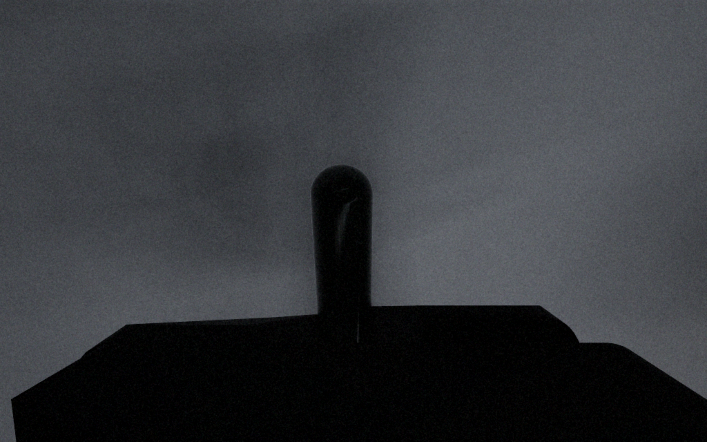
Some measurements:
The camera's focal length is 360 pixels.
Q: Is the surface at (201, 123) farther from the camera than the surface at (676, 313), or is it the other way around?
A: surface at (676, 313)
Q: Depth-wise, how much farther is the surface at (355, 130) than the surface at (370, 377) in inches? No need to be exact.
A: 4
Q: How far away does the surface at (436, 8) sit from the point where this was shot in inches? No need to be exact.
A: 5
